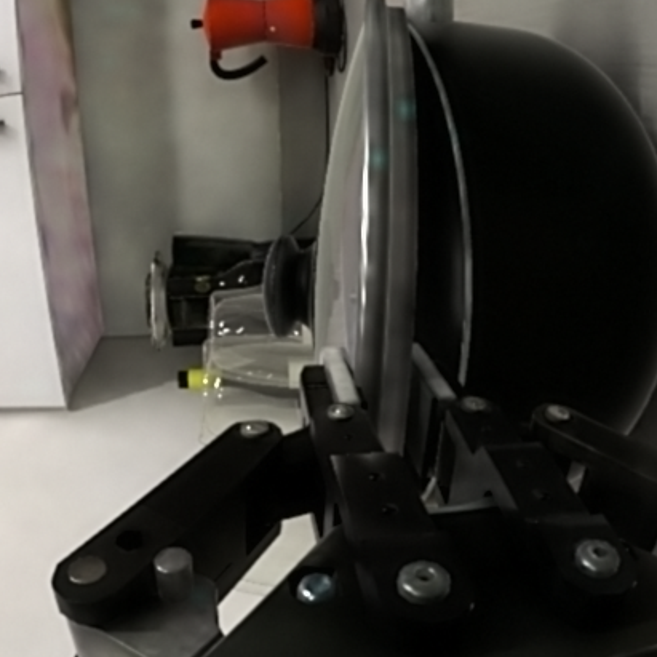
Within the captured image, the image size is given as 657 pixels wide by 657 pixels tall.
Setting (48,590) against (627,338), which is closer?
(627,338)

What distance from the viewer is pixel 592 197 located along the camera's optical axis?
0.614ft

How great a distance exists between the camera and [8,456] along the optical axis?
2.646 ft

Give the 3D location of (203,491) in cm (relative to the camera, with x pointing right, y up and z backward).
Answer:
(-2.1, -2.8, -9.7)

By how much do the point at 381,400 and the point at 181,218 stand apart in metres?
1.10

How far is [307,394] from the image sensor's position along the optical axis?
14.3cm

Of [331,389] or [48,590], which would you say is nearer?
[331,389]

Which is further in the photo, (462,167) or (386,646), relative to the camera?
(462,167)

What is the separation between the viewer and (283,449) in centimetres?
11.9

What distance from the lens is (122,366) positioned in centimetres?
110.8

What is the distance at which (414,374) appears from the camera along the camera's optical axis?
5.81 inches

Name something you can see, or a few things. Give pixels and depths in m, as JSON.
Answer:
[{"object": "red moka pot", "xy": [227, 26], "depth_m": 0.867}]

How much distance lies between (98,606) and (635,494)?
9.8 cm

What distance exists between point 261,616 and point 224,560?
30 mm

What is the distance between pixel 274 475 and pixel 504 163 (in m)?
0.13

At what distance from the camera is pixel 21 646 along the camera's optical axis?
495mm

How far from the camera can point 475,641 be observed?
7.0 cm

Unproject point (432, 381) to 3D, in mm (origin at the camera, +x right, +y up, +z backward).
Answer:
(25, -13, -143)
